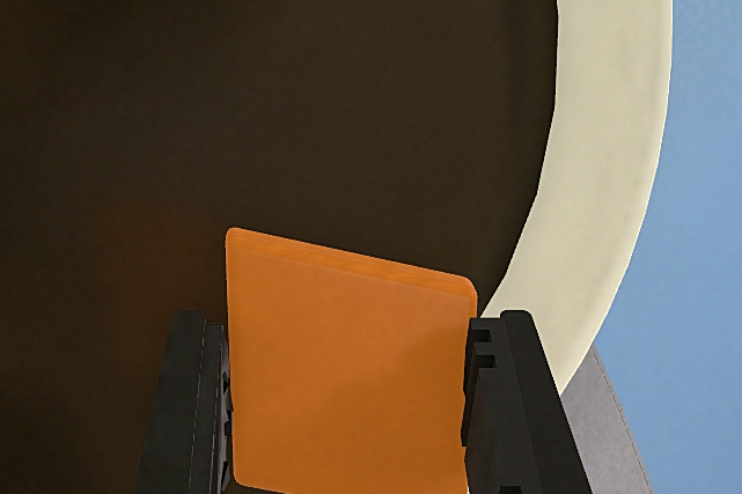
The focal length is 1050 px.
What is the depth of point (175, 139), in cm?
15.9
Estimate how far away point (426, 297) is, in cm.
12.3
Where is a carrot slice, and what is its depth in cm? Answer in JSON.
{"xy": [346, 404], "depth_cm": 12.7}
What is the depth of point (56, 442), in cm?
15.7
